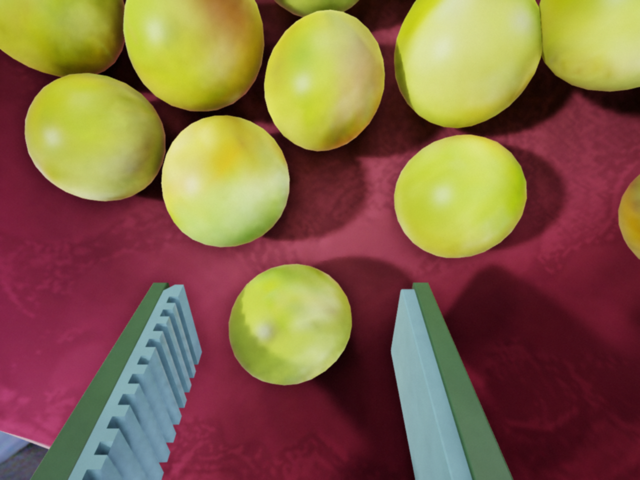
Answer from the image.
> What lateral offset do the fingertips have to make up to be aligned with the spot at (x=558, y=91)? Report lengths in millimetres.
right by 81 millimetres
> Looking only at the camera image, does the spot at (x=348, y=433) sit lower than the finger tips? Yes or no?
yes
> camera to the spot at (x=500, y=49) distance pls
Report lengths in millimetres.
about 83 millimetres
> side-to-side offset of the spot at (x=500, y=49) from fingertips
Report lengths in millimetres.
right by 47 millimetres
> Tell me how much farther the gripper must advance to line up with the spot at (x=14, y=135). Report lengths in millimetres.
about 36 millimetres
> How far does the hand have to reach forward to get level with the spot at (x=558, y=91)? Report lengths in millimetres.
about 56 millimetres
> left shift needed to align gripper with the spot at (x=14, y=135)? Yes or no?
yes
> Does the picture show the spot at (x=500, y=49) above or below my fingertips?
above
